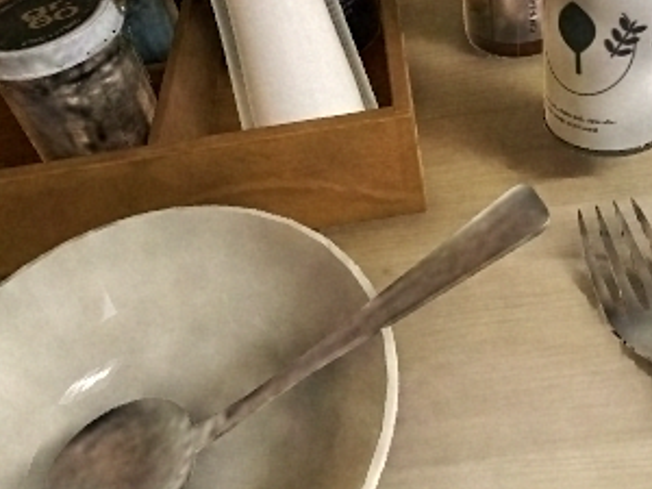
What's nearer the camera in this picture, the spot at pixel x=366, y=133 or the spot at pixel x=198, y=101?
spot at pixel x=366, y=133
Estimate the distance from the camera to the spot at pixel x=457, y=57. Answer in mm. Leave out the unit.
371
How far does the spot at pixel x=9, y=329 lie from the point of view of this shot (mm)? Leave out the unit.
249
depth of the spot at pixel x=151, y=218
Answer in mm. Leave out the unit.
256
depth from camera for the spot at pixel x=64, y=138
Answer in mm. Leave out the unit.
290
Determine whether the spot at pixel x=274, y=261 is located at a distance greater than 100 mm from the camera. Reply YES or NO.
YES
